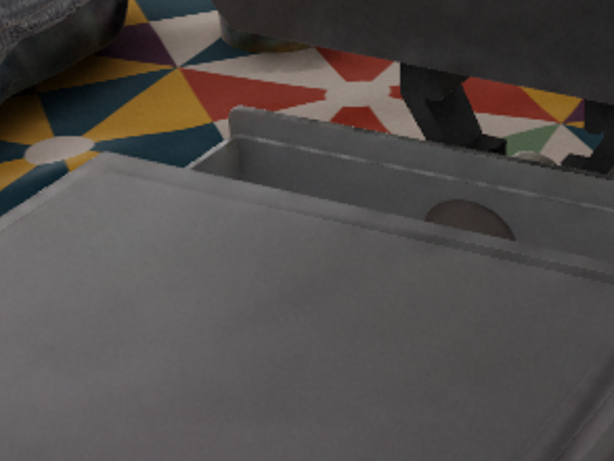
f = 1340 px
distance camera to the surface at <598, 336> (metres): 0.266
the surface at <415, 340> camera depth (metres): 0.269
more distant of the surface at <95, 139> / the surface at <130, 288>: surface at <95, 139>
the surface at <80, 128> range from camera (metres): 0.833
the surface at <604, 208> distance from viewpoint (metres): 0.343
